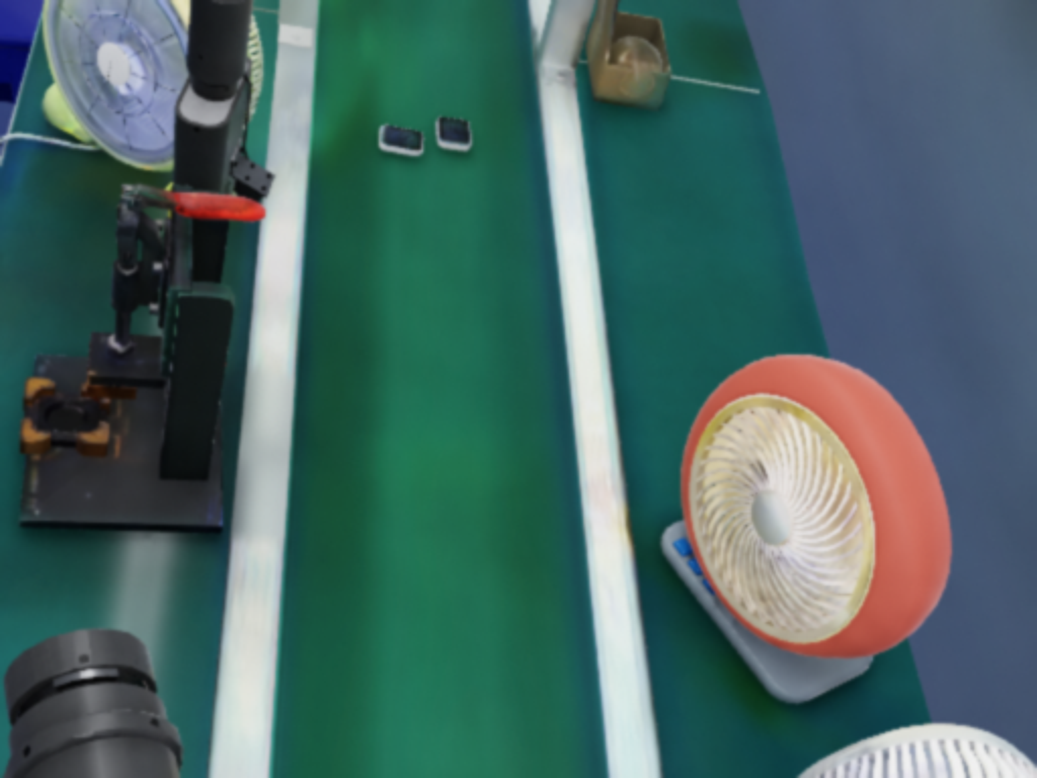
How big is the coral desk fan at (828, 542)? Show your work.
Real span ≈ 25.0 cm
Edge pixels: (713, 391), (903, 639)
Span in pixels = √((903 − 713)² + (639 − 391)²) = 312 px
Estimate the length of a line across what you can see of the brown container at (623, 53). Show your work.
Real span ≈ 10.4 cm
Edge pixels: (585, 47), (668, 61)
Span in pixels = √((668 − 585)² + (61 − 47)²) = 84 px
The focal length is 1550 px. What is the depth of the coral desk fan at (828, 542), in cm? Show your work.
Depth = focal length × real span / span in pixels = 1550 × 25.0 / 312 = 124.2 cm
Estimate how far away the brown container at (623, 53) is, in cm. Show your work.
Depth = focal length × real span / span in pixels = 1550 × 10.4 / 84 = 191.9 cm
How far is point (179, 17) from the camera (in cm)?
137.8
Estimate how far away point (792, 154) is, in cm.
314.4
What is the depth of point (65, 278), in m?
1.427
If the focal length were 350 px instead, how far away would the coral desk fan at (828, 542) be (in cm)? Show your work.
Depth = focal length × real span / span in pixels = 350 × 25.0 / 312 = 28.0 cm
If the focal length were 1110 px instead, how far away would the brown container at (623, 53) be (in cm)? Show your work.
Depth = focal length × real span / span in pixels = 1110 × 10.4 / 84 = 137.4 cm
